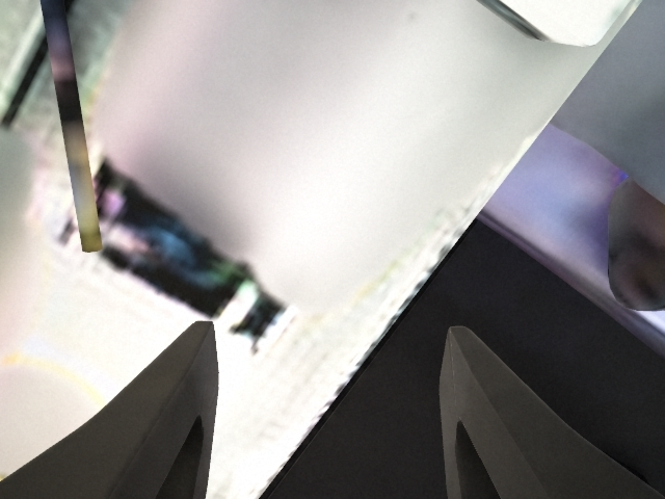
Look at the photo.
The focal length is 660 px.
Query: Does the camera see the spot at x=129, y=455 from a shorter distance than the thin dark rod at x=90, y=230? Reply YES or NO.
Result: YES
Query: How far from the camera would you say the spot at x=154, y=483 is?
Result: 7.4cm or so.
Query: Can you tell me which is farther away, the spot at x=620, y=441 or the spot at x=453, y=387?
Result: The spot at x=620, y=441, it's more distant.
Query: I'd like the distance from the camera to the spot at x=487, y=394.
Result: Around 8.2cm.
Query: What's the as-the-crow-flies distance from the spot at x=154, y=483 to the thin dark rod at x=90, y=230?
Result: Around 6.4cm, point to point.
